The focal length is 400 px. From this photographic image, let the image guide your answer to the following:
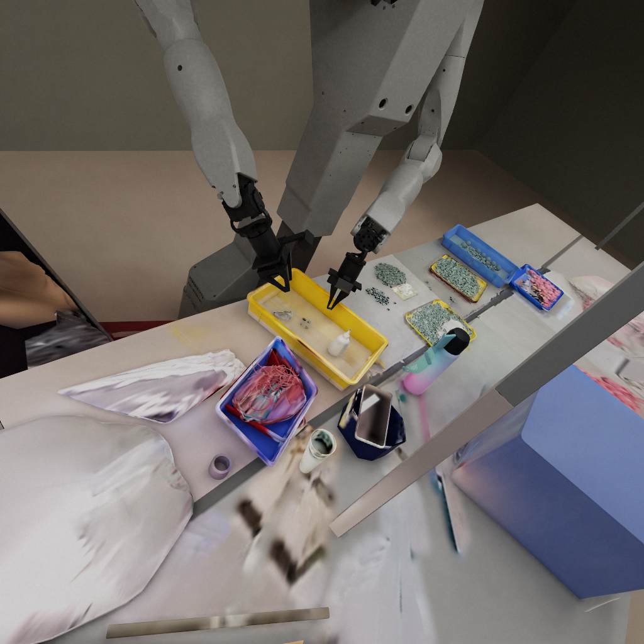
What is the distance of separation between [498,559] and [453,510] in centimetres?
13.5

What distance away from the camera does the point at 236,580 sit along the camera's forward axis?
67.3 cm

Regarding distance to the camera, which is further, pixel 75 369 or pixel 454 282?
pixel 454 282

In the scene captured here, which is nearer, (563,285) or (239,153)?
(239,153)

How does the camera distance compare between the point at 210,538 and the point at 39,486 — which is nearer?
the point at 39,486

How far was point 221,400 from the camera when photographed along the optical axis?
32.27 inches

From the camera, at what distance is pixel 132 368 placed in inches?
33.76

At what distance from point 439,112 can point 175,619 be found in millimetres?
1390

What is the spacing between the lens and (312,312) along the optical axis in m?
1.22

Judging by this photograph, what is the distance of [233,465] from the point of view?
0.80 m

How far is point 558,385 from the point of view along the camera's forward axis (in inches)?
40.73

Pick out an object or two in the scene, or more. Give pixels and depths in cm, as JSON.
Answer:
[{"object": "cup", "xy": [321, 440], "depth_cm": 84.6}, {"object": "phone", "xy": [370, 401], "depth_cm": 95.9}, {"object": "blue bin", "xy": [539, 286], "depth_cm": 199.7}]

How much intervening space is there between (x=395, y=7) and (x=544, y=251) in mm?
2016

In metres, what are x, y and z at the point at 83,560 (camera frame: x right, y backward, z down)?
(-0.352, -0.585, 0.352)

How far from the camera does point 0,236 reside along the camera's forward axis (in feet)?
3.58

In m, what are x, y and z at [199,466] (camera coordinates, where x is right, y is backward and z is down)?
(-0.239, -0.774, 0.284)

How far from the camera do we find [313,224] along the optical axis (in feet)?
4.48

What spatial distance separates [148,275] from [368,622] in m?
1.86
